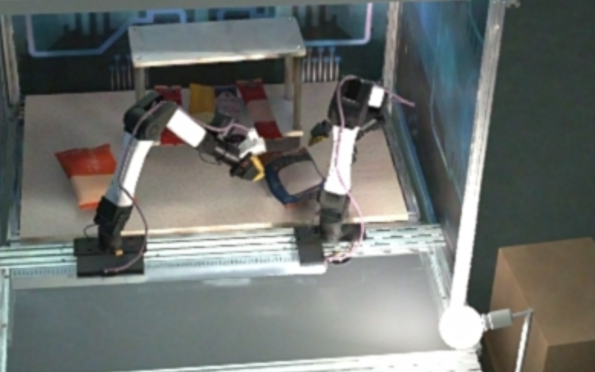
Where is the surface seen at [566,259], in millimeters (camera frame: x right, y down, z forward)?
(753, 205, 3902)

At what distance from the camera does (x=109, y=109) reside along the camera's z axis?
172.90 inches

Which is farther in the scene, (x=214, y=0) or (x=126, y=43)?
(x=126, y=43)

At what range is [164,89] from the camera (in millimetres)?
4346

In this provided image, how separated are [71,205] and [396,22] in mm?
1187

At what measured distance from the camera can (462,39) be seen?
11.789ft

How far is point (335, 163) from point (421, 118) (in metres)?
0.497

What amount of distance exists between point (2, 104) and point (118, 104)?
0.360 meters

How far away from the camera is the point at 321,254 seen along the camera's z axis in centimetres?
384.9

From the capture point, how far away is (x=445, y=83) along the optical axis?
12.516 feet

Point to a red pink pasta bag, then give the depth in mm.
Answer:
(269, 127), 4186 mm

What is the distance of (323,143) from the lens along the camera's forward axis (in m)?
4.286

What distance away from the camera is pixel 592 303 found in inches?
148.03

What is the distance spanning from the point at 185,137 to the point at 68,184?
0.466 m

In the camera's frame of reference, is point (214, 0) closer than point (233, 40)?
Yes

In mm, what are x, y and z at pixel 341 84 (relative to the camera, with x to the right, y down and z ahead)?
(119, -271, 3741)

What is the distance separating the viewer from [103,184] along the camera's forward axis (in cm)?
403.3
